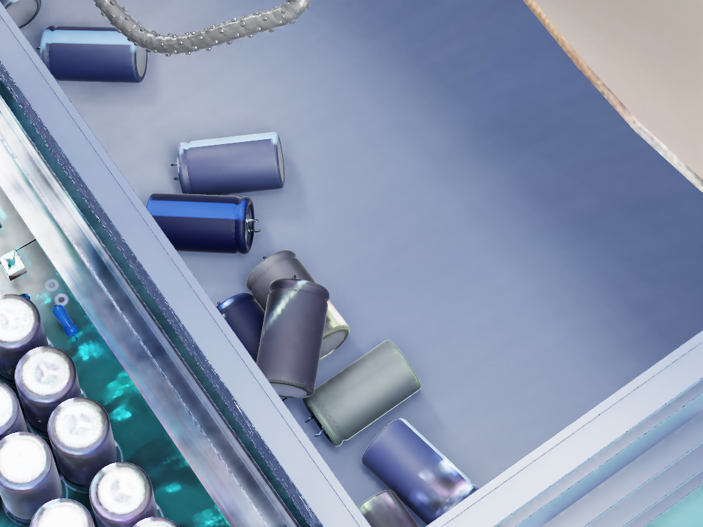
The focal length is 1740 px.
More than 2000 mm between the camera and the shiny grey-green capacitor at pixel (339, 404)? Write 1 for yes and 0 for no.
0

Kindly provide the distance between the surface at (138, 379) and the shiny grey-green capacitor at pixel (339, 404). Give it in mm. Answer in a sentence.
The distance separating the surface at (138, 379) and the shiny grey-green capacitor at pixel (339, 404) is roughly 142 mm.

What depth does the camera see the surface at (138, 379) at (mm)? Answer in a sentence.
The z-distance from the camera to the surface at (138, 379) is 1064 mm.

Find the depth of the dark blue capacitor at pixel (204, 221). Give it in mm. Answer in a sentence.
The z-distance from the camera to the dark blue capacitor at pixel (204, 221) is 1045 mm.

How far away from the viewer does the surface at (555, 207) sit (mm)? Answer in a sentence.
Measured from the camera, the surface at (555, 207) is 1062 mm away.

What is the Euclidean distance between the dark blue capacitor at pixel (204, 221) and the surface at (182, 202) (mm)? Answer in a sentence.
The 3D distance between the dark blue capacitor at pixel (204, 221) and the surface at (182, 202) comes to 19 mm.

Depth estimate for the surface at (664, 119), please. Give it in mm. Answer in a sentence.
The surface at (664, 119) sits 609 mm from the camera.

